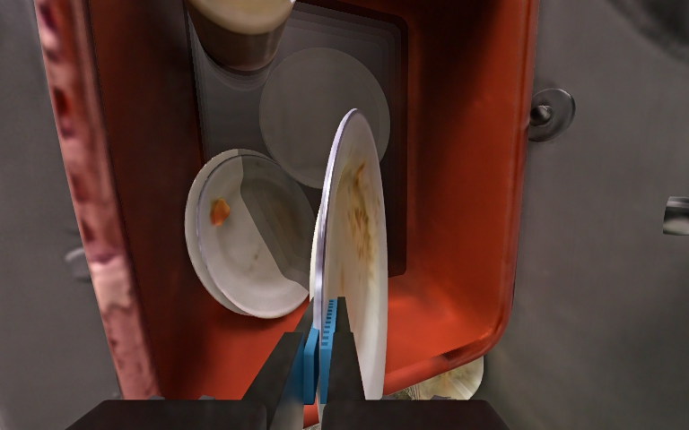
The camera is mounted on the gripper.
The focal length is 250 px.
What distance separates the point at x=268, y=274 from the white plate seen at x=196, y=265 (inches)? 4.8
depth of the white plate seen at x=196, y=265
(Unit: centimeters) 28.1
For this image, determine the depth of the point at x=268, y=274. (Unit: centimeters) 38.7
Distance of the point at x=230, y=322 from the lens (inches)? 14.3
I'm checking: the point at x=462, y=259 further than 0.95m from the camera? no
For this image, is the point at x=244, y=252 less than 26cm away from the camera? no
